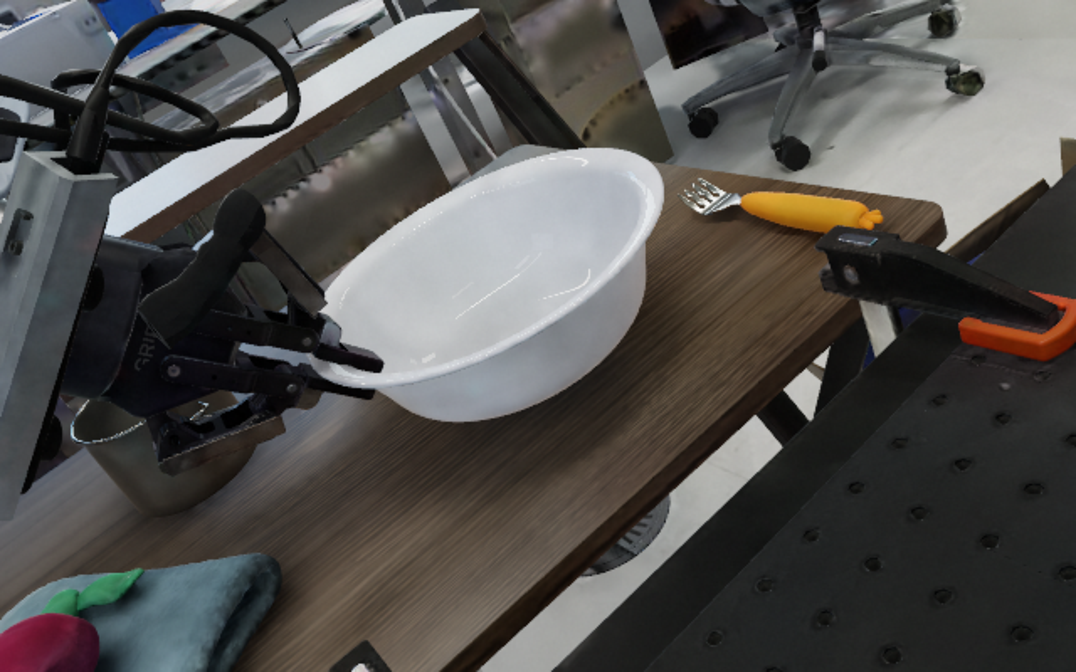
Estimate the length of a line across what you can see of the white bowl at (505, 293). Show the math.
Actual size ≈ 18.0 cm
Edges: (329, 379), (660, 214)
Size in the image = √((660 − 329)² + (379 − 214)²) = 370 px
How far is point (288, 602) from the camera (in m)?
0.510
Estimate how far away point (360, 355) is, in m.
0.512
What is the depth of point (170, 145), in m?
0.380
